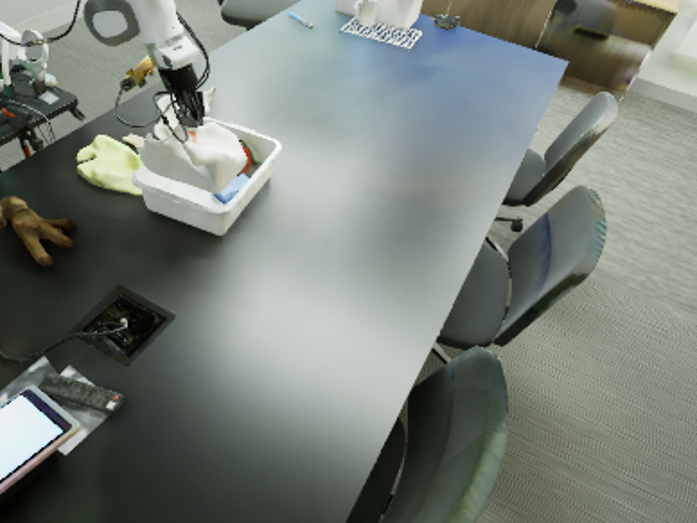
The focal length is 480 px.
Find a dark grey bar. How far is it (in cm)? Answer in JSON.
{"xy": [112, 403], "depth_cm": 92.5}
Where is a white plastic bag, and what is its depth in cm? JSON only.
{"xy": [171, 159], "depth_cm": 110.3}
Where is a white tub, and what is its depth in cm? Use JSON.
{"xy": [401, 0], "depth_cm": 206.1}
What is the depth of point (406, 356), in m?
1.090
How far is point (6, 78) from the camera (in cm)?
129.8
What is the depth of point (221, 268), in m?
1.189
